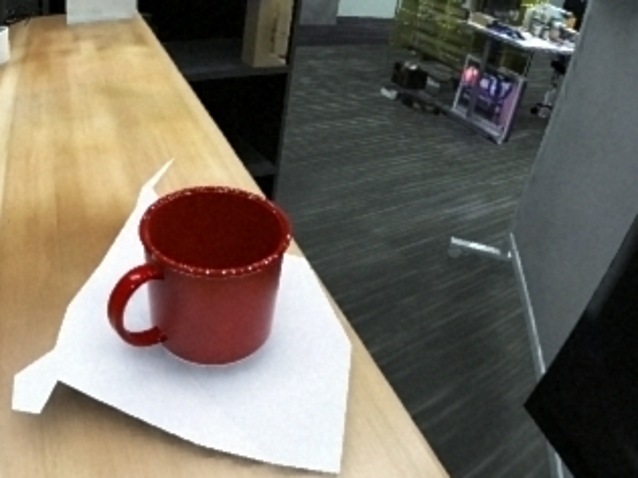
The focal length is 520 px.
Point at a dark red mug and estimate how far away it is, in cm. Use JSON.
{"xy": [205, 276], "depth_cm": 26.3}
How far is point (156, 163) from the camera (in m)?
0.51
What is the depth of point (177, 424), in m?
0.27
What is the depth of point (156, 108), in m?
0.62
